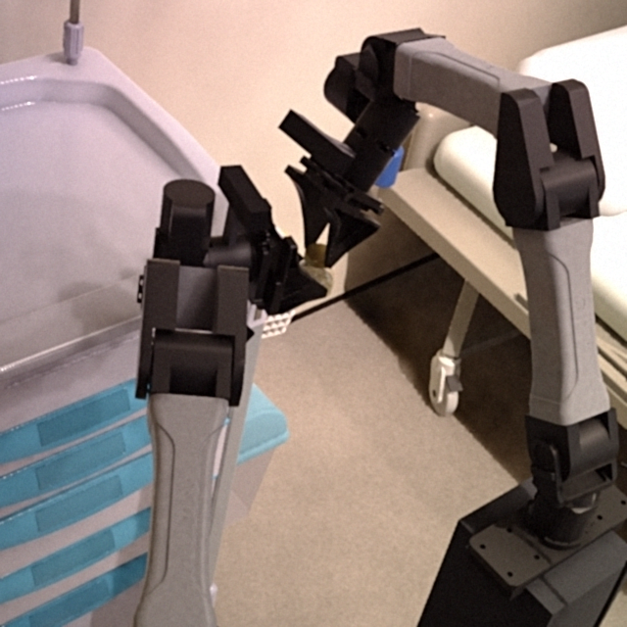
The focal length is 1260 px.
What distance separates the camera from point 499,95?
3.878 feet

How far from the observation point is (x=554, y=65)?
2517 mm

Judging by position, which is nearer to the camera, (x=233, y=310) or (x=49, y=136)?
(x=233, y=310)

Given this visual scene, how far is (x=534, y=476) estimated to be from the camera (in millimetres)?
1263

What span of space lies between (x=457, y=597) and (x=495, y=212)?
4.345 feet

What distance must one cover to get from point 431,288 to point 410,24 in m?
0.783

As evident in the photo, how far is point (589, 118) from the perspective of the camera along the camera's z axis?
1186 millimetres

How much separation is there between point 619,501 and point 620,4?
1976mm

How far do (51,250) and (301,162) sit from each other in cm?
34.8

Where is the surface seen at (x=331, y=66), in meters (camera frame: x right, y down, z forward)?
(0.035, -0.481, 2.443)

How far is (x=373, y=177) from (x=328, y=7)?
102.7cm

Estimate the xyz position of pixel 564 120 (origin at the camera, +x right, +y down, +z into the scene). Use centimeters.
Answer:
(23.8, -18.2, 118.8)

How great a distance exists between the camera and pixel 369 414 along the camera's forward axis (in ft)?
9.000

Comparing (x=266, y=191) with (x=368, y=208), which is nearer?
(x=368, y=208)

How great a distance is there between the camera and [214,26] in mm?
2162

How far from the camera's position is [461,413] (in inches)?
110.05

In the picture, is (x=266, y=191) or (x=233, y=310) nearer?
(x=233, y=310)

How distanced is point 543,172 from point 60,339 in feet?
1.884

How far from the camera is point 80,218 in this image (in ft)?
5.218

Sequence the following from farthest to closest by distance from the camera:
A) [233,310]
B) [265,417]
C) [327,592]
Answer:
[327,592] > [265,417] > [233,310]

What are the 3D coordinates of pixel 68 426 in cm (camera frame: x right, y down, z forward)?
(-29.4, 13.6, 150.8)

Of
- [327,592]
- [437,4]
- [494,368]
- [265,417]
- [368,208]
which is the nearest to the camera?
[368,208]

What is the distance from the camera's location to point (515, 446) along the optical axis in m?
2.749
